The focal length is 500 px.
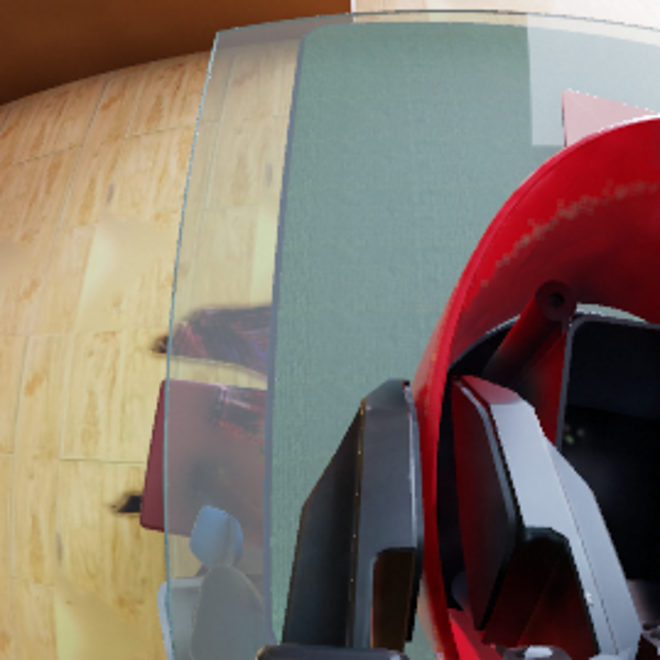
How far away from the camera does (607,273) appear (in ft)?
0.664

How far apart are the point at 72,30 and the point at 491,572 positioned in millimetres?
1779

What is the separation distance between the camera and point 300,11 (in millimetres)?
1271

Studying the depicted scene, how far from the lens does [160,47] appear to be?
138.1 cm

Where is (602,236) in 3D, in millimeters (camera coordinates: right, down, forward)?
(101, -36, 165)

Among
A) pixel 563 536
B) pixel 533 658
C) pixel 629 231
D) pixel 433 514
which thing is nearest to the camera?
pixel 533 658

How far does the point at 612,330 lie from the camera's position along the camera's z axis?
0.478ft

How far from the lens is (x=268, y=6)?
1253mm

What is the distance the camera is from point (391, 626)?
0.060 meters

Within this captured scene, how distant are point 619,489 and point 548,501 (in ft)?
0.709

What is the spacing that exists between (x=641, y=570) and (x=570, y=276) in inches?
6.38

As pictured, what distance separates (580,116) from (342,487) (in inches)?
14.67

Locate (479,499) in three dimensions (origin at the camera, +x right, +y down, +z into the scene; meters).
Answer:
(0.022, 0.025, 0.070)

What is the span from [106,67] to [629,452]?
1.799 m

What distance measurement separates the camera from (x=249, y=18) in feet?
4.247

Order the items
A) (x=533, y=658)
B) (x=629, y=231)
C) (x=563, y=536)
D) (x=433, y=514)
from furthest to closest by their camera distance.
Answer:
1. (x=629, y=231)
2. (x=433, y=514)
3. (x=563, y=536)
4. (x=533, y=658)

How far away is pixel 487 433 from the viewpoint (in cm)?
6.8

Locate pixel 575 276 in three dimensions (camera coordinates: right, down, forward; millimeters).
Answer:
(109, -25, 205)

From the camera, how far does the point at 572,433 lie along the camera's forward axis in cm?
23.4

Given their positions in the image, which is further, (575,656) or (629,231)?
(629,231)

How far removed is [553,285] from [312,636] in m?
0.143
